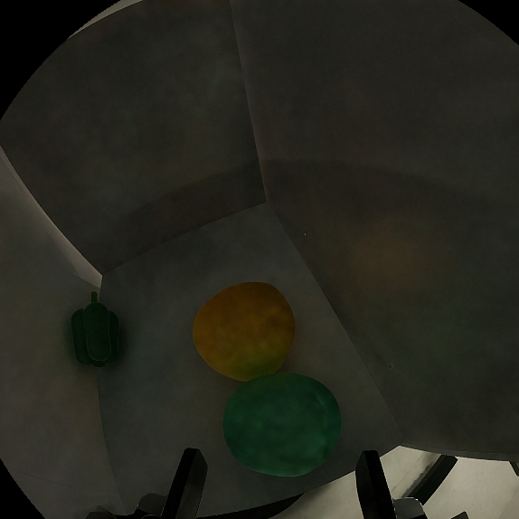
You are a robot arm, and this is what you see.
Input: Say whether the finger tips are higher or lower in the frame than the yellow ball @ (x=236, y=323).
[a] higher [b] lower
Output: b
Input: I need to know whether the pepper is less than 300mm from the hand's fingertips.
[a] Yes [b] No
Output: a
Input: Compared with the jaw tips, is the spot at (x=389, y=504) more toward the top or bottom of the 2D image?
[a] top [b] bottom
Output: b
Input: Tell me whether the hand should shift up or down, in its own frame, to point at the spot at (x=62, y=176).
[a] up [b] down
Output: a
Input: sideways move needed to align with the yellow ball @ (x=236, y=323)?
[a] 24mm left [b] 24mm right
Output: a
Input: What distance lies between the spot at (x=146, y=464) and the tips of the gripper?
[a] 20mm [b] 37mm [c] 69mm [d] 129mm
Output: d
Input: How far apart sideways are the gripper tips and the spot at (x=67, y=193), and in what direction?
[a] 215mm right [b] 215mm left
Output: b
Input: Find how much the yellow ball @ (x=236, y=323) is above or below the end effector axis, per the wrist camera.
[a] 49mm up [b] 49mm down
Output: a
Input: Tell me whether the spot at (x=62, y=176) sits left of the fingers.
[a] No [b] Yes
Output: b
